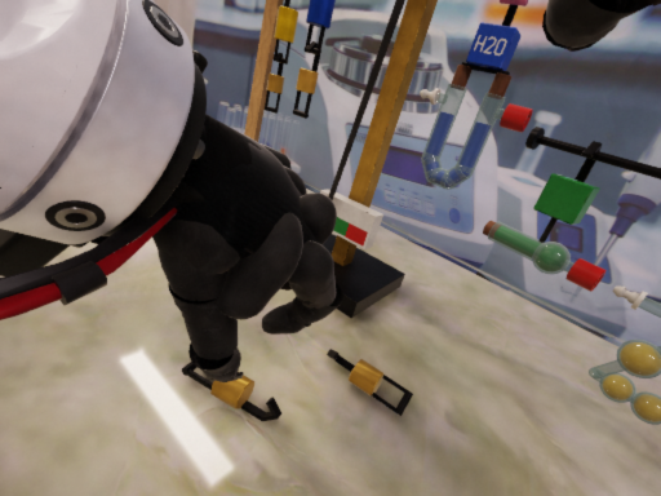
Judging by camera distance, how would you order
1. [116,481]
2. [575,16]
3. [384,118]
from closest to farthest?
[575,16] → [116,481] → [384,118]

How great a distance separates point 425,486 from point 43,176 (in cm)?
25.8

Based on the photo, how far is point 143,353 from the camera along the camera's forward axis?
0.27m

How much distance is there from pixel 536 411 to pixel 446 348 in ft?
0.31

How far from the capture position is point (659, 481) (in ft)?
0.94

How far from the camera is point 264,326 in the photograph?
24.7 cm

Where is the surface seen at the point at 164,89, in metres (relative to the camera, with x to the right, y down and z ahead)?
(-0.042, -0.040, 0.091)

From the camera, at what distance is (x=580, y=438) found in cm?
30.6

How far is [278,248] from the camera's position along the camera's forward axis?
15.5 centimetres

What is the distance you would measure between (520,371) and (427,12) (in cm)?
36.5

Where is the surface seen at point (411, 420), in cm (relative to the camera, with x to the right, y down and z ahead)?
(6.2, 13.3, 27.5)

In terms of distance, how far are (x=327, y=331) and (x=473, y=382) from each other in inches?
5.70

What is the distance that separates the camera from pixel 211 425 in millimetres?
228

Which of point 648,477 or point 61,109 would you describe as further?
point 648,477

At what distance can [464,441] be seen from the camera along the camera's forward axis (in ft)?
0.89

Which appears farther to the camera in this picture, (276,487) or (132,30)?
(276,487)

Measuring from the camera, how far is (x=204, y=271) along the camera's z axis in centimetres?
14.7
